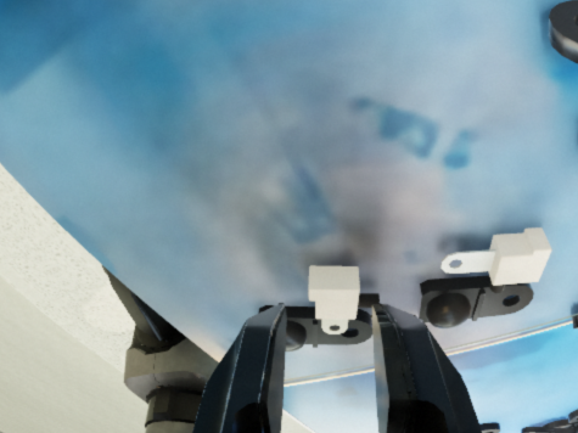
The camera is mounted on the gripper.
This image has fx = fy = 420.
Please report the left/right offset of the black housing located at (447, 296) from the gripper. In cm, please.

Maybe 4.0 centimeters right.

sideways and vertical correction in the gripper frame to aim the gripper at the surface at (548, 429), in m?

Go 0.166 meters right and 0.160 meters down.

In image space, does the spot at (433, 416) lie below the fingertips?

Yes.

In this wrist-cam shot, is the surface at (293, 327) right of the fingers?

No

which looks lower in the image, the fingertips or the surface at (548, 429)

In the image, the surface at (548, 429) appears lower than the fingertips.

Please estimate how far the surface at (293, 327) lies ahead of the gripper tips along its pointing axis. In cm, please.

About 1.3 centimeters.

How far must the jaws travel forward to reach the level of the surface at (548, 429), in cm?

Still 6.5 centimeters.

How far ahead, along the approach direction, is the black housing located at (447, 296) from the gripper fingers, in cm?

Around 0.8 centimeters to go.

